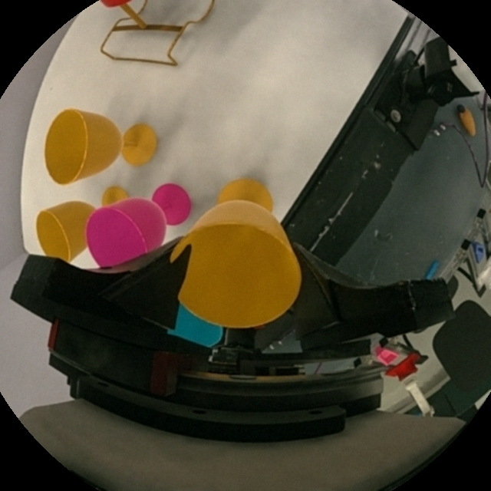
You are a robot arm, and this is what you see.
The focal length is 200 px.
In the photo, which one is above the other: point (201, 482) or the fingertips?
The fingertips.
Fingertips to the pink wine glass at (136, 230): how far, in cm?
Approx. 18.1 centimetres.
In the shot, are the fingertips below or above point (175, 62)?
Below.
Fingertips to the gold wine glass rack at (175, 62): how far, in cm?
Approx. 29.7 centimetres.
